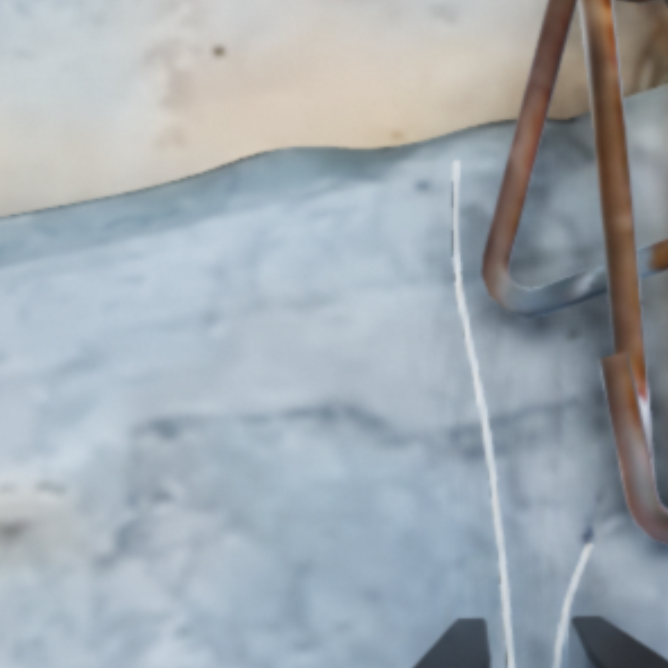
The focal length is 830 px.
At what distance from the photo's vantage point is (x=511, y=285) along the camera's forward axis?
154mm

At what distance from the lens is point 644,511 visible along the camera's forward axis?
0.438 feet

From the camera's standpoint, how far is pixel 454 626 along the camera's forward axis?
99 mm

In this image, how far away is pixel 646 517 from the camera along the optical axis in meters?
0.133

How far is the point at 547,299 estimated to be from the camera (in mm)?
150
